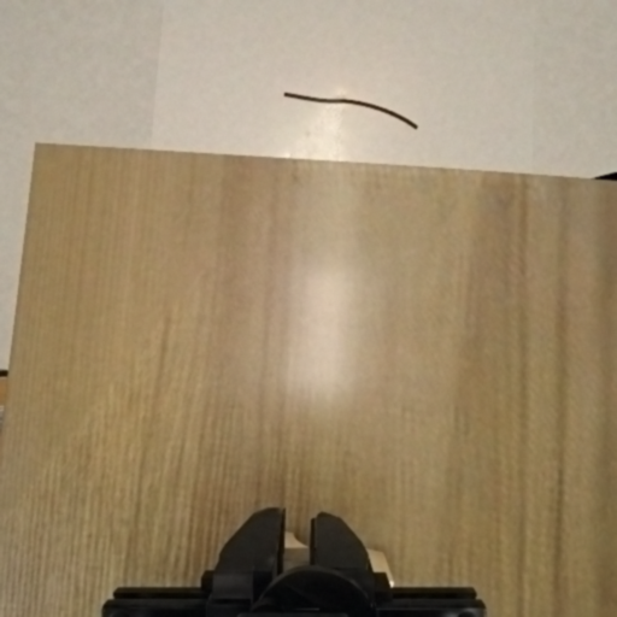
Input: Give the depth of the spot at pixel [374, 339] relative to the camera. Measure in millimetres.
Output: Around 249 millimetres.
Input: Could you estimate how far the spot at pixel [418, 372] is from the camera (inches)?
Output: 9.7 inches.
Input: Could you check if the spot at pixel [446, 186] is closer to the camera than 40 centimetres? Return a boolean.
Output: true
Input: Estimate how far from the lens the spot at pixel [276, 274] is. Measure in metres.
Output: The spot at pixel [276, 274] sits about 0.252 metres away.
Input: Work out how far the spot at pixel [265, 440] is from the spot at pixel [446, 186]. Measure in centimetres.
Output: Just about 17.5 centimetres.
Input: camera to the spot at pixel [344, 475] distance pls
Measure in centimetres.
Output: I'd estimate 24.3 centimetres.
